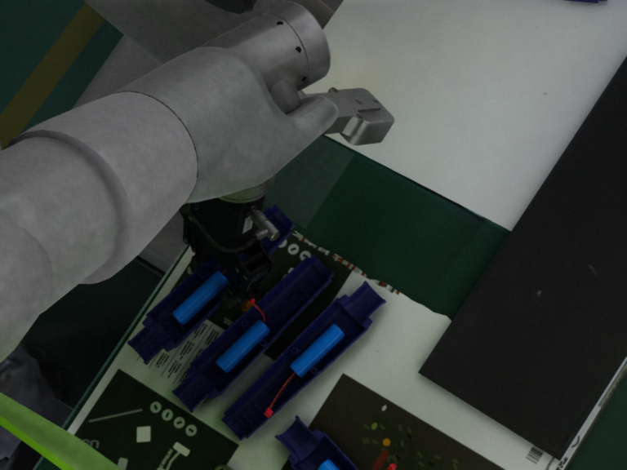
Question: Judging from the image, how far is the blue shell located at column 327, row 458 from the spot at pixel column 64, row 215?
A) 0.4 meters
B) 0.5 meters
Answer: B)

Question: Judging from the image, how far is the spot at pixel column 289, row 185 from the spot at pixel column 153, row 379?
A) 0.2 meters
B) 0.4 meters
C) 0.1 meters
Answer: A)

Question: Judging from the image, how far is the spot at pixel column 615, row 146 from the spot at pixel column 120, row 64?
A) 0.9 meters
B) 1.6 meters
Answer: A)

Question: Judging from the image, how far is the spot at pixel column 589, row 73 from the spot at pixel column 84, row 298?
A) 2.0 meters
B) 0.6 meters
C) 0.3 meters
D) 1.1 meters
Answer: D)

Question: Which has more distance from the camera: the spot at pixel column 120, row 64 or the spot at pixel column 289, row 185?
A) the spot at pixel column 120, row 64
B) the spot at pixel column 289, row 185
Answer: A)

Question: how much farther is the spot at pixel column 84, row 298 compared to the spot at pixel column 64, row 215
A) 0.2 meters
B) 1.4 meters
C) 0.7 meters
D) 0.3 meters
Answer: B)

